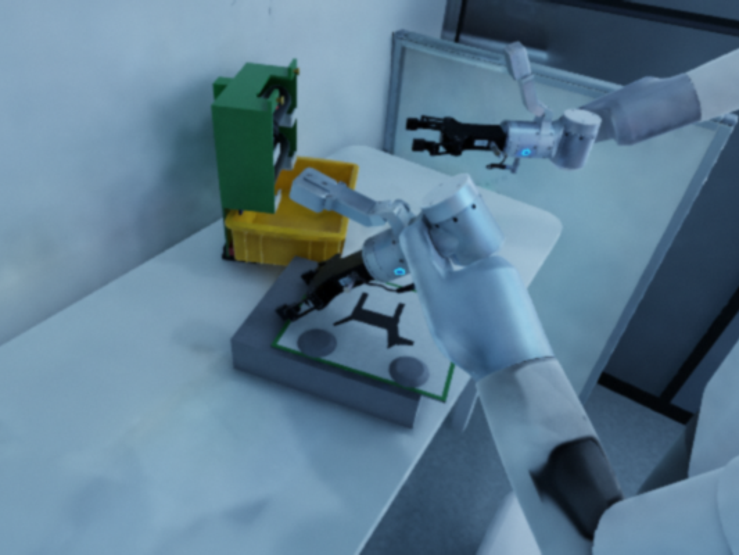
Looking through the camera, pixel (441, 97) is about 1.203m away.
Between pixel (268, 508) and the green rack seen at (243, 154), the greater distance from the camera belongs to the green rack seen at (243, 154).
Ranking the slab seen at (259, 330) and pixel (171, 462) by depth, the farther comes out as the slab seen at (259, 330).
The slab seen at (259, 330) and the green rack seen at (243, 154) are 0.241m apart.
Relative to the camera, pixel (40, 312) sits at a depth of 0.707m.
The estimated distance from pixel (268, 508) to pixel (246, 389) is 0.160m.
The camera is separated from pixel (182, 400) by 0.630m.
